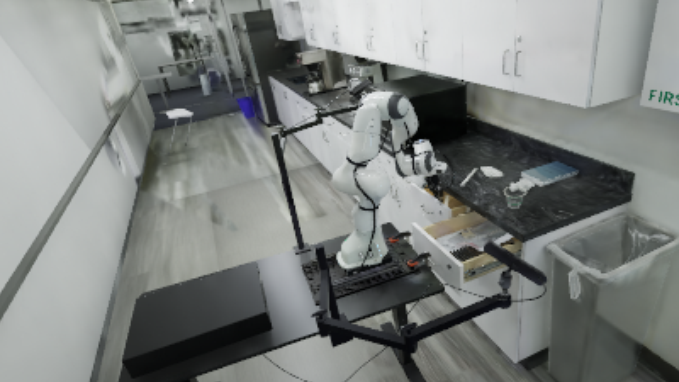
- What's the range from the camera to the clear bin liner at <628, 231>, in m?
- about 1.69 m
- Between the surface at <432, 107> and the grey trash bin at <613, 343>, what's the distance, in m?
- about 1.61 m
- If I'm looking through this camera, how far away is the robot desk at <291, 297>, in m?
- about 1.70 m
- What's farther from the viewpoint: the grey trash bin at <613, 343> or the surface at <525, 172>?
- the surface at <525, 172>
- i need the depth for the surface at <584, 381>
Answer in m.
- about 1.71 m
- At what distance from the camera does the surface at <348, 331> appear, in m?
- about 1.08 m
